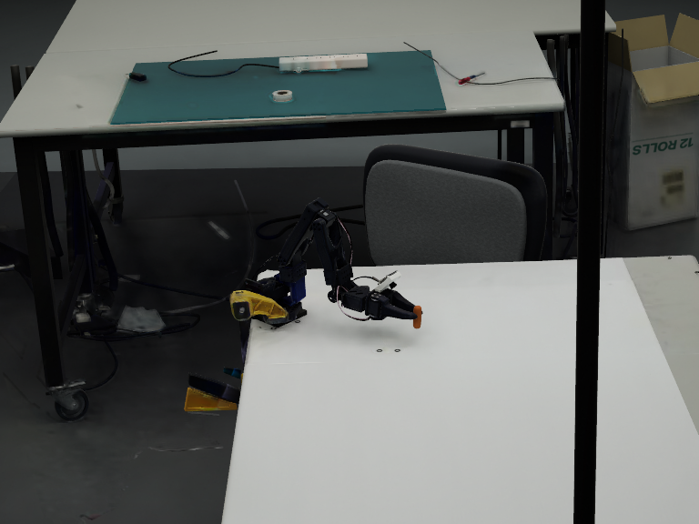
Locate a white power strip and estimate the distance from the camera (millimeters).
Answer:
(289,64), 4611 millimeters

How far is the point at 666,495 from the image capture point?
7.834 feet

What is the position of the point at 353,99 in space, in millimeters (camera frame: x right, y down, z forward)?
(11, -449, 4349)

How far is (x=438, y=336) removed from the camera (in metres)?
2.937

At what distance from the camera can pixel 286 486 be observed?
2461mm

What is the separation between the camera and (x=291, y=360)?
112.92 inches

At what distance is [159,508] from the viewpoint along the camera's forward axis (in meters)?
4.185

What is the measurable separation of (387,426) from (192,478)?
1.796 m

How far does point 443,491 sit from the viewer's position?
95.48 inches

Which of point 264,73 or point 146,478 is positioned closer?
point 146,478

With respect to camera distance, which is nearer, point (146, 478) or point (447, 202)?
point (447, 202)

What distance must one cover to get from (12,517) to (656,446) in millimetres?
2189

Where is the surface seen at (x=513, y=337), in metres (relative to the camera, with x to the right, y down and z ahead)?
(0.305, 0.139, 2.920)

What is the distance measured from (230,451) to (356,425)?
1.867 metres

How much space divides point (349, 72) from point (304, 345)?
182.3cm

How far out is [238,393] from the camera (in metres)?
3.019

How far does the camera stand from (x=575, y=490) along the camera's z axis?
1730mm

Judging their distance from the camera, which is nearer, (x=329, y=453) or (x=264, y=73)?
(x=329, y=453)
